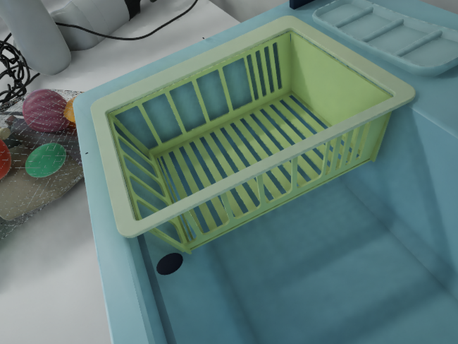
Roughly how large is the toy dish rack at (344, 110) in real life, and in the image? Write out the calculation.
True size ≈ 18.2 cm
Edges: (108, 192), (383, 69)
Apparent size = √((383 − 108)² + (192 − 69)²) = 301 px
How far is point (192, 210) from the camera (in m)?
0.228
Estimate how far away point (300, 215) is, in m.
0.254
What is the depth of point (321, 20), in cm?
23.9
